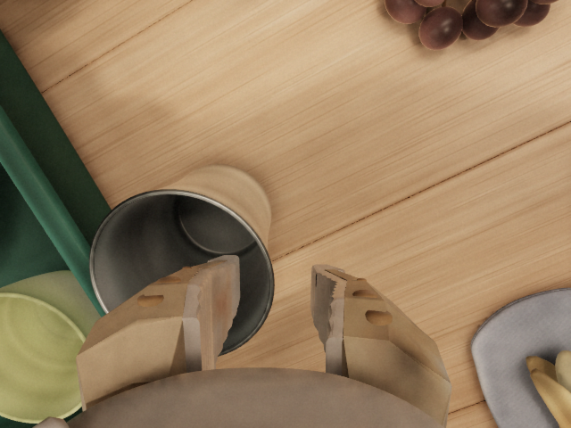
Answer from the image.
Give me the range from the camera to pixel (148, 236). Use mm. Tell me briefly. 266 mm, roughly.
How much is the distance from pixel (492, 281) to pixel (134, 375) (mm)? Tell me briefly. Just about 249 mm.
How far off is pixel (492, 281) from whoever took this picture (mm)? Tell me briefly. It's roughly 311 mm from the lens.
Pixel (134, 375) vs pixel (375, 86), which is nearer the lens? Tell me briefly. Pixel (134, 375), by the look of it.
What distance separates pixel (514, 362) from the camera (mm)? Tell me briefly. I'd say 318 mm.
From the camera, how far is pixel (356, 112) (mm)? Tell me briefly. The depth is 284 mm.
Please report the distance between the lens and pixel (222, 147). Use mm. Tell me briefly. 296 mm.
